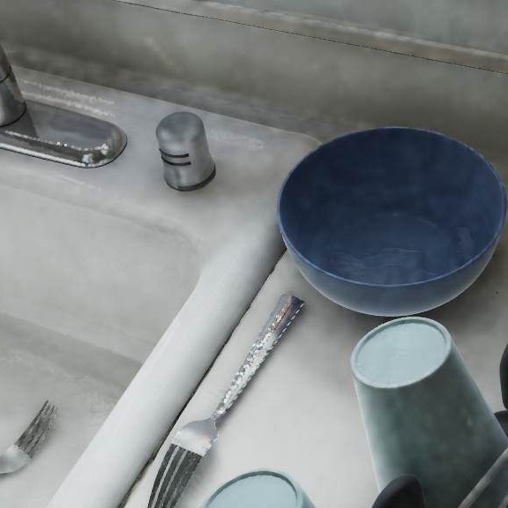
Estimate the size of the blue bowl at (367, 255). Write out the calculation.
True size: about 16.9 cm
Opposite edges: (278, 221), (504, 221)
Size in the image = 504 - 278 = 226 px
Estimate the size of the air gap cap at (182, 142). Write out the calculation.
True size: about 6.8 cm
Opposite edges: (175, 113), (194, 190)
Size in the image = sqrt((194 - 175)^2 + (190 - 113)^2) = 79 px
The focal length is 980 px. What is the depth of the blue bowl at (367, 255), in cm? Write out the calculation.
Distance = focal length * true size / size in the image = 980 * 16.9 / 226 = 73.3 cm
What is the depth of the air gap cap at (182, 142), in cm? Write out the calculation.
Distance = focal length * true size / size in the image = 980 * 6.8 / 79 = 84.4 cm
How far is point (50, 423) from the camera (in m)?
0.915
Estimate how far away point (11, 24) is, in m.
0.996
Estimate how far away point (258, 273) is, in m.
0.766
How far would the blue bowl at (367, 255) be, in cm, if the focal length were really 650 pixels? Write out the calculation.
Distance = focal length * true size / size in the image = 650 * 16.9 / 226 = 48.6 cm
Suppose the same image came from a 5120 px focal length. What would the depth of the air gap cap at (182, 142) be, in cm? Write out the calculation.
Distance = focal length * true size / size in the image = 5120 * 6.8 / 79 = 440.7 cm
